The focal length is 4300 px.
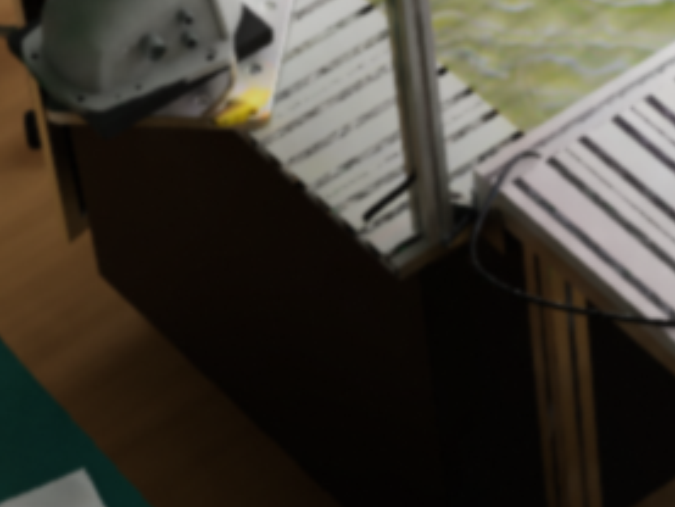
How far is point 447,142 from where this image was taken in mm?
4181

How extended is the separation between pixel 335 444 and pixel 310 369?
0.104 m

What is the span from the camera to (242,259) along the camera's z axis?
15.008 feet

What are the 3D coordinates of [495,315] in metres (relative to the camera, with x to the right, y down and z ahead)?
(0.159, 0.062, 4.310)

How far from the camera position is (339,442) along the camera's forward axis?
4615mm

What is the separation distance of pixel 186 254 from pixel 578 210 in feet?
2.691

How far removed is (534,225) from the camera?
3990mm

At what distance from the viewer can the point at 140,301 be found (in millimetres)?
4915

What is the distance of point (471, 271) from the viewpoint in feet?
13.917

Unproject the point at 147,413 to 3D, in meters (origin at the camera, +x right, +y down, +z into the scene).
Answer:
(-0.219, 0.184, 4.970)

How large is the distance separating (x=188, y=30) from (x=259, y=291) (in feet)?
1.546

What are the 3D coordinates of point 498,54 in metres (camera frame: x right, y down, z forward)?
(0.159, -0.196, 4.243)

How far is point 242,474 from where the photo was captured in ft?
16.055

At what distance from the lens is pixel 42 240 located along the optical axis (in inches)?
203.71

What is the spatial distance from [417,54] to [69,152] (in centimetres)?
110.4

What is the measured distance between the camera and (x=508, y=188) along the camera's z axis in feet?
13.175
